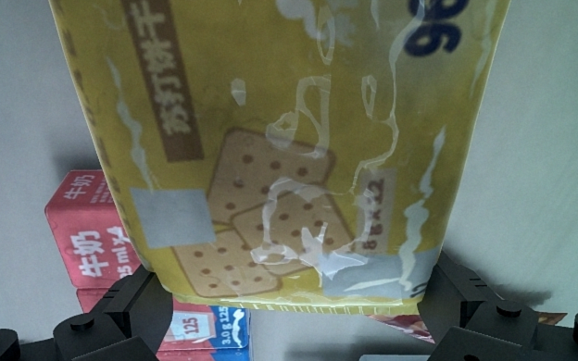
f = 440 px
Need to know the nearer one: the spot at pixel (332, 236) or the spot at pixel (480, 267).
spot at pixel (332, 236)
Say the depth of the spot at pixel (77, 241). In cm, please.
19.3
Distance of the spot at pixel (323, 212) from camera < 7 centimeters? Answer yes or no.
No
Which of these two is further from the camera: the spot at pixel (539, 6), the spot at pixel (186, 328)?
spot at pixel (186, 328)
Check whether the distance from the camera to the spot at pixel (267, 168) is below 6.7 centimeters. Answer yes or no.
No
